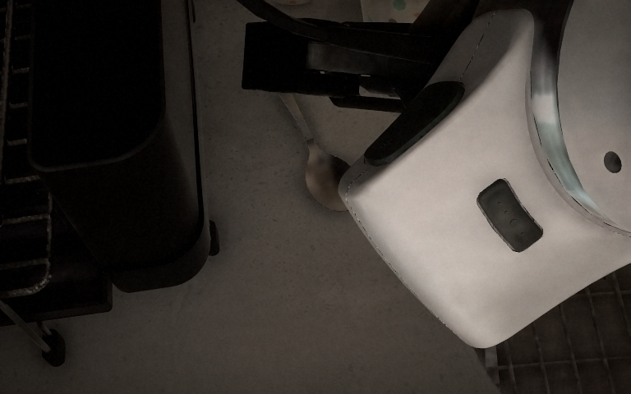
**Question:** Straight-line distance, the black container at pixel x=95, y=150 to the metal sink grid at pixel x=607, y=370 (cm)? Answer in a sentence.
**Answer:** A string stretched from the black container at pixel x=95, y=150 to the metal sink grid at pixel x=607, y=370 would measure 47.0 cm.

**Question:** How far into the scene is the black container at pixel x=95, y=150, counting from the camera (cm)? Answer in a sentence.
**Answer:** The depth of the black container at pixel x=95, y=150 is 46.8 cm.

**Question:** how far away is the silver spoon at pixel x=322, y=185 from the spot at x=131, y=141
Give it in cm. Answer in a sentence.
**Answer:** A string stretched from the spot at x=131, y=141 to the silver spoon at pixel x=322, y=185 would measure 13.3 cm.

